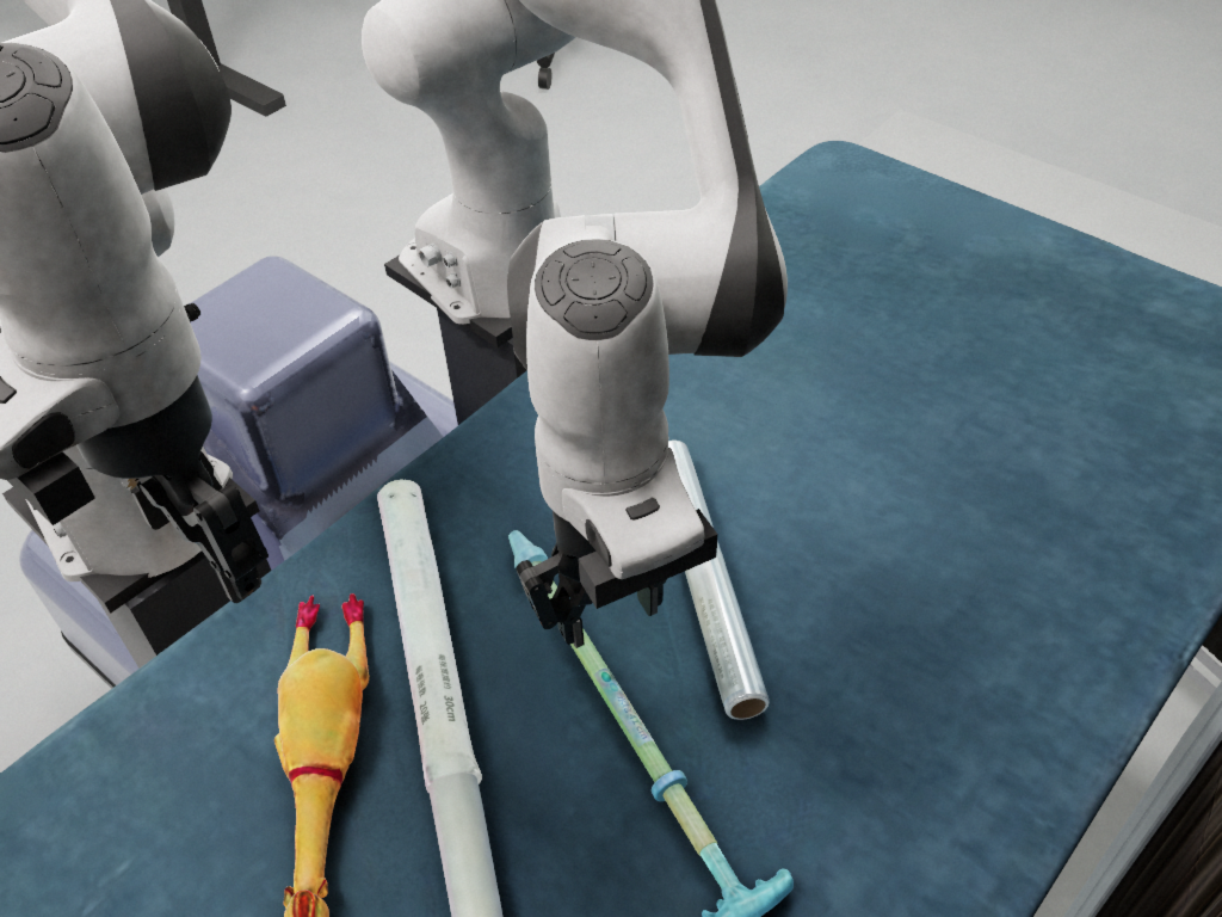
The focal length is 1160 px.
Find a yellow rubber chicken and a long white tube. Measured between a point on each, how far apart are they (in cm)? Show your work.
Yellow rubber chicken: pixel (337, 678), depth ~ 97.3 cm
Long white tube: pixel (438, 732), depth ~ 96.0 cm
Gap in the image plane ~ 9.6 cm
Depth gap = 97.3 - 96.0 = 1.3 cm
Straight-line distance = sqrt(gap in the image plane**2 + depth gap**2) = sqrt(9.6**2 + 1.3**2) = 9.7 cm
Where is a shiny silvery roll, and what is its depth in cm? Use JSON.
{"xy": [733, 658], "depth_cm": 100.1}
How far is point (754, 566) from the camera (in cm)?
111.3
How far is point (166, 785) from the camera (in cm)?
97.7
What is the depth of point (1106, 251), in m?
1.42
